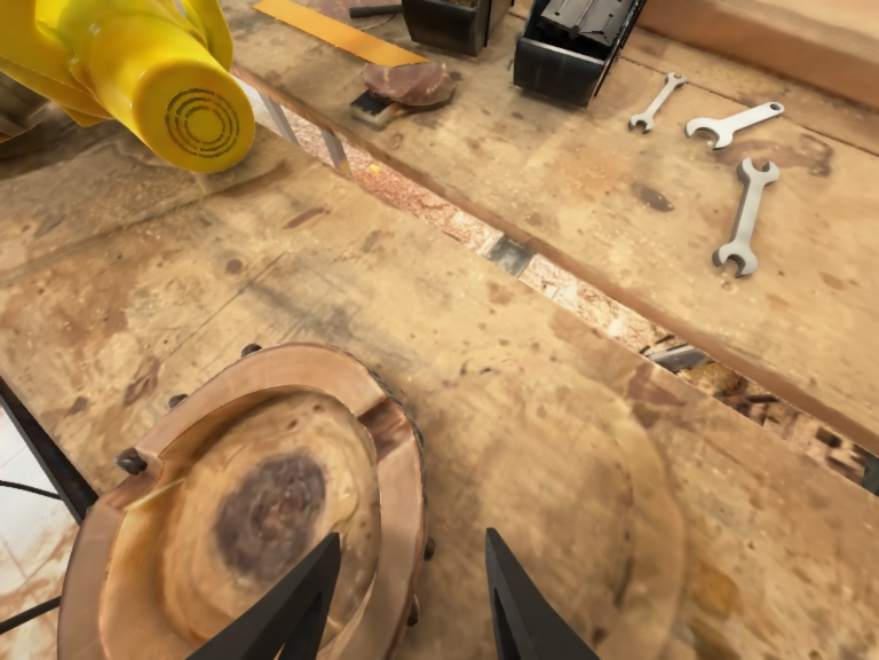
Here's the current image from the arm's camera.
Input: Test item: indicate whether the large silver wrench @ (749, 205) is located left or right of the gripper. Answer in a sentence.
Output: To grasp the large silver wrench @ (749, 205), the jaws have to slide right.
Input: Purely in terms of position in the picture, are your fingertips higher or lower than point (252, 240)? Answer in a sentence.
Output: In the picture, the fingertips appear lower than point (252, 240).
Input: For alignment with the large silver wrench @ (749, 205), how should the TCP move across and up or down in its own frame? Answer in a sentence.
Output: The in-plane displacement from the gripper axis to the large silver wrench @ (749, 205) amounts to 27.4 cm right and 16.4 cm up.
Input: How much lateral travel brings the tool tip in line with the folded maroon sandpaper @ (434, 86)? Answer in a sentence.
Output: Measured sideways from the fingers, the position of the folded maroon sandpaper is 0.4 cm right.
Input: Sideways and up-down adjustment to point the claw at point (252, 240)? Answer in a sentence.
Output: Pointing the fingers straight at point (252, 240) calls for a shift of 14.9 cm left and 13.4 cm up.
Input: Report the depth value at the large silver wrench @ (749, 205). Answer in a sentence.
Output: In camera coordinates, the large silver wrench @ (749, 205) has a depth of 21.8 cm.
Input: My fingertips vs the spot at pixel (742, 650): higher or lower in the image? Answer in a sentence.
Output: In the image, the fingertips appear higher than the spot at pixel (742, 650).
